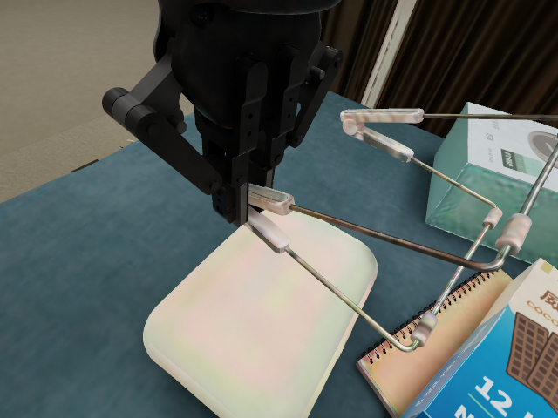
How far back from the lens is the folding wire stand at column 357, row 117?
279 mm
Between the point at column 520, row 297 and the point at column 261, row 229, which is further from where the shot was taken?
the point at column 520, row 297
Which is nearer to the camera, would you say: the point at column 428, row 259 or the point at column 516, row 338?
the point at column 516, row 338
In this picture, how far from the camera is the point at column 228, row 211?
187 mm
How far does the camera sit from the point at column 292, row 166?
435 mm
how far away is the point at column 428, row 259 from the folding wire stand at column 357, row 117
186 mm
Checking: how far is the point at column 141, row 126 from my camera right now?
108 mm
